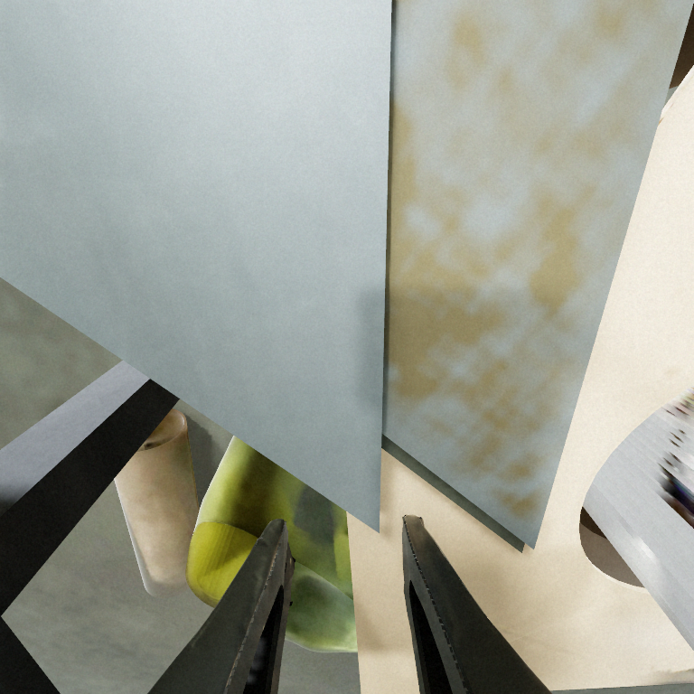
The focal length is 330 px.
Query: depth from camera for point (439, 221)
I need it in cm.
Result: 6.2
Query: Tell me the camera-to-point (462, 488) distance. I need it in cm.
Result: 9.0
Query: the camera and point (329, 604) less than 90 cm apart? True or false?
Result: true
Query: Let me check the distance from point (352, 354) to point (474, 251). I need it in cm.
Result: 3.2
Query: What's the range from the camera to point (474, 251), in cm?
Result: 6.4
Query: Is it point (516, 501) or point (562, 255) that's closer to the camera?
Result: point (562, 255)
